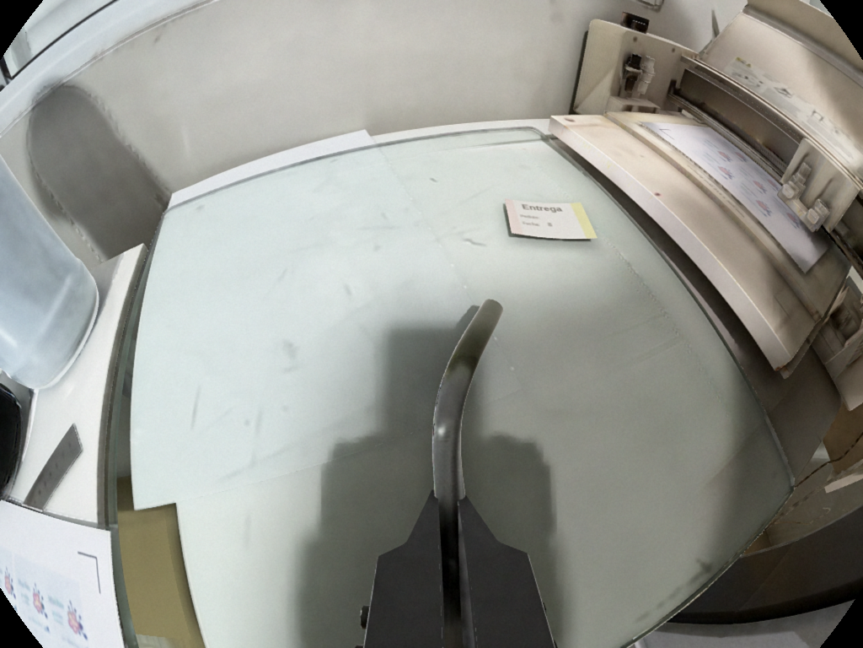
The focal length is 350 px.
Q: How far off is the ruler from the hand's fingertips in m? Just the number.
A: 0.234
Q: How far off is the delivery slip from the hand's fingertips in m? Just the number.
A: 0.189
